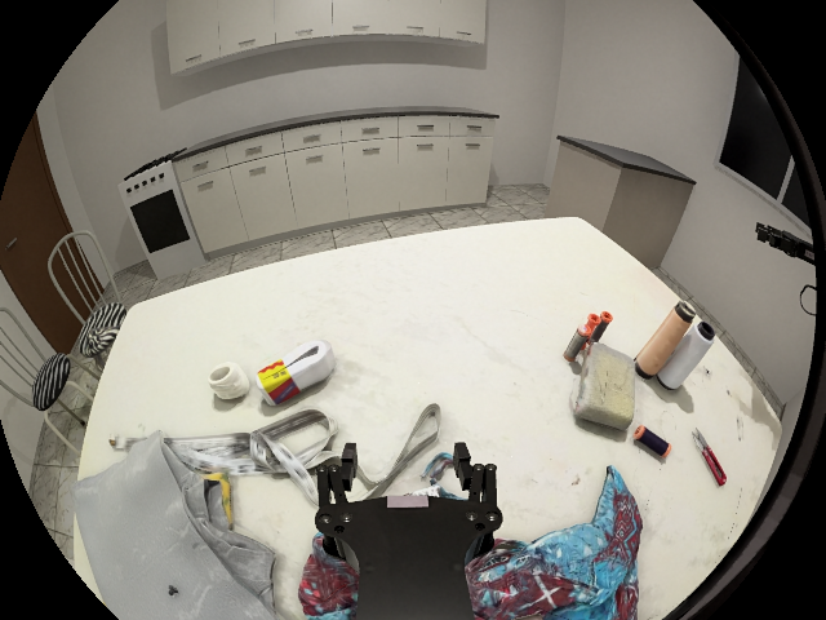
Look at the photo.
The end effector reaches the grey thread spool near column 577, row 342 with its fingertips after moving 0.231m to the right, 0.019m up and 0.164m forward.
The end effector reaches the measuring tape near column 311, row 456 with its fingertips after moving 0.097m to the left, 0.073m down and 0.081m forward.
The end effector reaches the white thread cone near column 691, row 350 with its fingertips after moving 0.392m to the right, 0.022m up and 0.081m forward.
